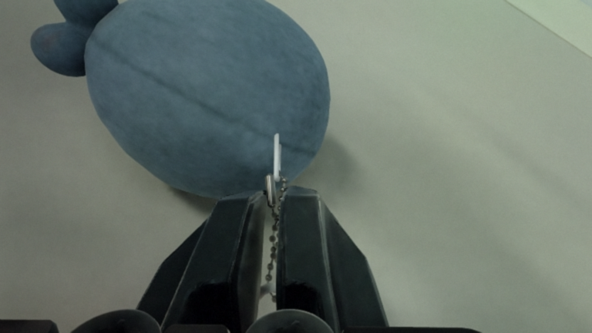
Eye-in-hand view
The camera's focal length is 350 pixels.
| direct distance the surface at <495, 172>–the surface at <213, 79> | 18 cm |
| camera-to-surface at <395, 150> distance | 19 cm |
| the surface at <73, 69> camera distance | 11 cm |
